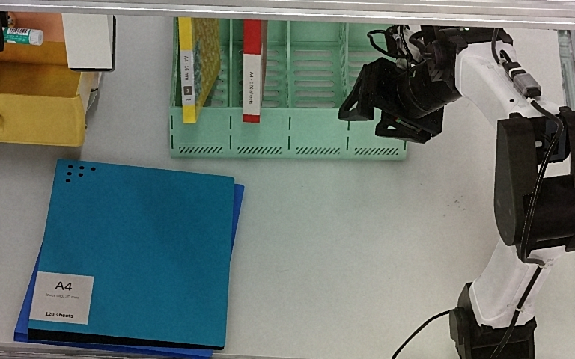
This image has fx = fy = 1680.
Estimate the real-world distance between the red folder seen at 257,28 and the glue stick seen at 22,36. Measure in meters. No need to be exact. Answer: Looks like 0.3 meters.
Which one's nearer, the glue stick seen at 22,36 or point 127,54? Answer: the glue stick seen at 22,36
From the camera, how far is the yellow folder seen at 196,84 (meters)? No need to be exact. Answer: Somewhere near 2.2 meters.
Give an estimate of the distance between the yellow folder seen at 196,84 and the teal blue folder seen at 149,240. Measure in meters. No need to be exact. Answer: They're about 0.2 meters apart.
